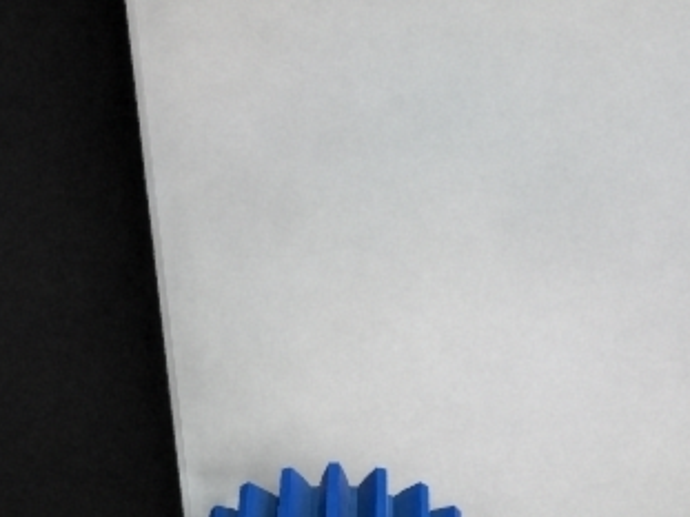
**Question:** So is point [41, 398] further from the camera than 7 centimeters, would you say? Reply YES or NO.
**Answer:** YES

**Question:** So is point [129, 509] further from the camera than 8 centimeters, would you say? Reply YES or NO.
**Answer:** YES

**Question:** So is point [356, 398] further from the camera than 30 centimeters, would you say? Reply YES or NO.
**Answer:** NO

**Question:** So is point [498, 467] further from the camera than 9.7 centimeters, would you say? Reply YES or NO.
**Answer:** YES

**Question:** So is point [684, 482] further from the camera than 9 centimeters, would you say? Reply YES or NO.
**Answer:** YES

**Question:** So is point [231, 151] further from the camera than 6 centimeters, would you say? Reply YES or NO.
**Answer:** YES

